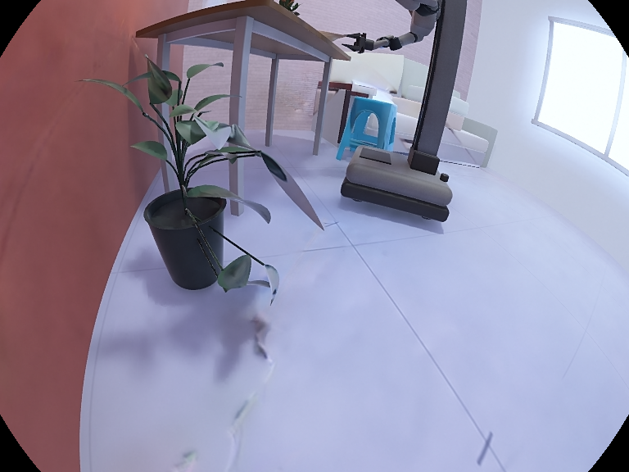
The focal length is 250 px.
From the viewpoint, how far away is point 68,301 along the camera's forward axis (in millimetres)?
335

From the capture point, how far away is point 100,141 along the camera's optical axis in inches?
20.09

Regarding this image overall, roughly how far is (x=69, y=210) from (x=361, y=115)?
1.90 m

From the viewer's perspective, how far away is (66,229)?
361 millimetres

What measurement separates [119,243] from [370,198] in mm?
979

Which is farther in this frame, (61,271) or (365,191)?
(365,191)

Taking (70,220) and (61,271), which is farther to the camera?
(70,220)

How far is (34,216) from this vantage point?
0.808ft

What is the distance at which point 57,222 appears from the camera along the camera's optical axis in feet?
1.07

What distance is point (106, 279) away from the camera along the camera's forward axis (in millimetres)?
545

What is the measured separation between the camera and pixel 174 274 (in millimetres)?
555

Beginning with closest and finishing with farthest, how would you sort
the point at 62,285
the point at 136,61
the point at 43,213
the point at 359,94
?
the point at 43,213, the point at 62,285, the point at 136,61, the point at 359,94

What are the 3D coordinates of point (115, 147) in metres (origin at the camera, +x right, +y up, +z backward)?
(-0.683, 0.301, -0.623)

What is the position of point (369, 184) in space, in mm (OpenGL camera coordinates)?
(228, 211, -995)

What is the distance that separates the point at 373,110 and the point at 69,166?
1.60m

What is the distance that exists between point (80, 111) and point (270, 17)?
60.6 cm

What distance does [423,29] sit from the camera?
73.5cm
